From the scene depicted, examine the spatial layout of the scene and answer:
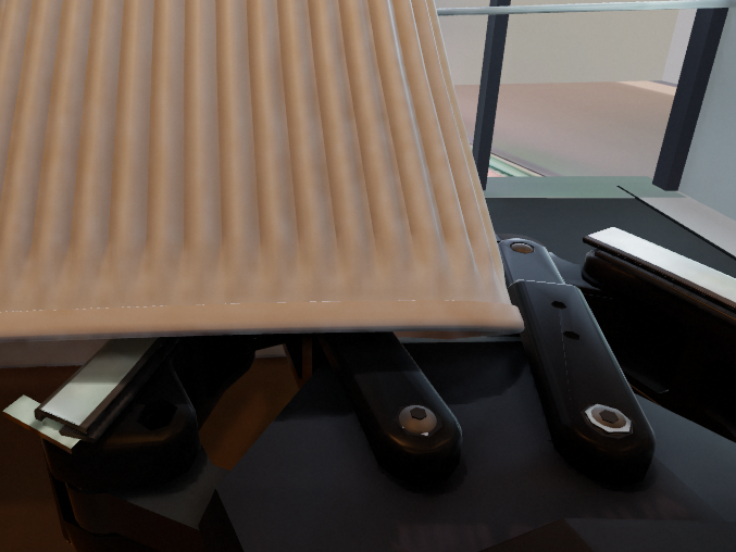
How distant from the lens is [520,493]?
0.251 ft

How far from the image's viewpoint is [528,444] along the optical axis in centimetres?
8.3

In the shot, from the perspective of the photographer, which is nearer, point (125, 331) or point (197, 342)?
point (125, 331)

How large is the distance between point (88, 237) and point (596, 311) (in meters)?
0.110

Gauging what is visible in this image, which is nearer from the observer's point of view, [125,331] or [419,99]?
[125,331]

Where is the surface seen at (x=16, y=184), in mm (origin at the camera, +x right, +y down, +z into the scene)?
(-59, -15, 73)

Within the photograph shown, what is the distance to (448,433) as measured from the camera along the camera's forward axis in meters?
0.075

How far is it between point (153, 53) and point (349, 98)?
38 mm

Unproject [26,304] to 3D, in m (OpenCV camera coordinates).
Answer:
(-0.053, 0.005, 0.071)

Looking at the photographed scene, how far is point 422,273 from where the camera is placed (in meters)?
0.085

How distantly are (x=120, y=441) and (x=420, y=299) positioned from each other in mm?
50

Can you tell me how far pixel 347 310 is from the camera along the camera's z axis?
3.13 inches

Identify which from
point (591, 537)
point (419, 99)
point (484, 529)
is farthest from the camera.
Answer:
point (419, 99)

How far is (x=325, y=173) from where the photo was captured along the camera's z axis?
0.086 metres

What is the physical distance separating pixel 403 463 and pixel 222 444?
26.0 cm

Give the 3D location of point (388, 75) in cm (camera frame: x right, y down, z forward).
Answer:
(0.3, -3.8, 9.2)

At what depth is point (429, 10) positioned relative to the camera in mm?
109

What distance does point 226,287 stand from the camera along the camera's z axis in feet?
0.254

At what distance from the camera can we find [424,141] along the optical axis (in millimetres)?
93

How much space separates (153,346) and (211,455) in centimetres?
24.1

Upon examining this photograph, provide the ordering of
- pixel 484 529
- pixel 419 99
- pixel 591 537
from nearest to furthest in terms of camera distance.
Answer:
pixel 591 537
pixel 484 529
pixel 419 99
